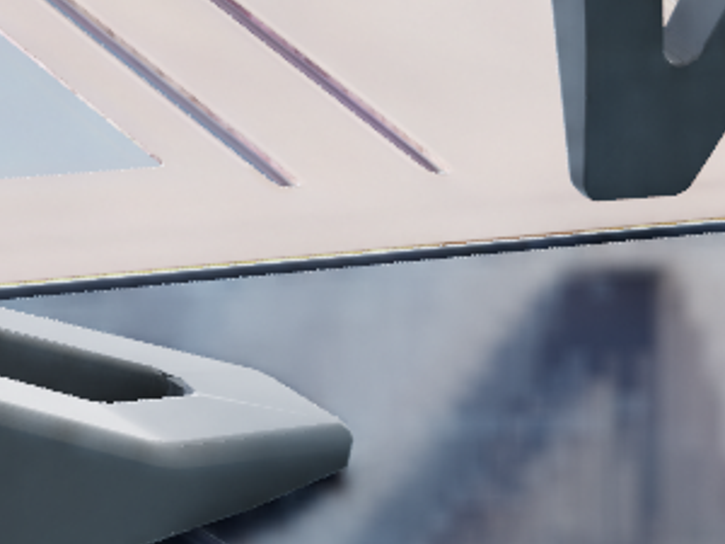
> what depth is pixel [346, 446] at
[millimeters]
531
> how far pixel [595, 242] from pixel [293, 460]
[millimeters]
90
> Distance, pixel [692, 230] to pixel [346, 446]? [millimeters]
93
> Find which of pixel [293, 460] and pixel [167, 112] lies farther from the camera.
pixel [167, 112]
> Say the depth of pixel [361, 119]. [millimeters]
647
